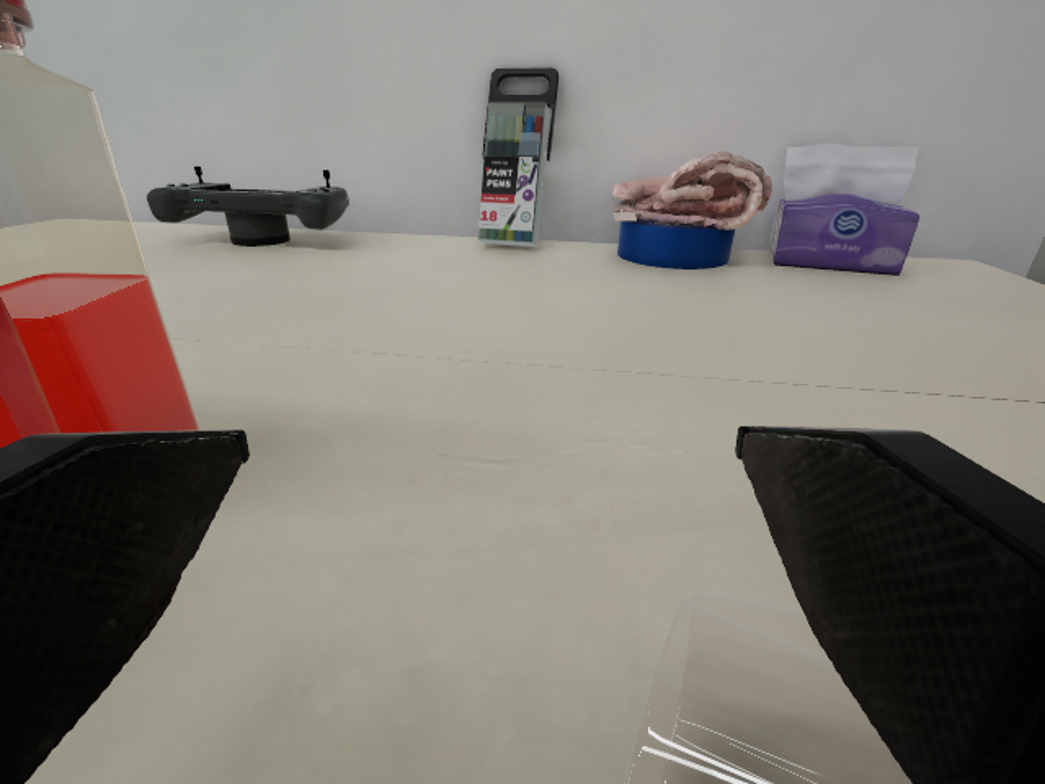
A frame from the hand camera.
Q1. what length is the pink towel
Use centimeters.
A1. 14.4

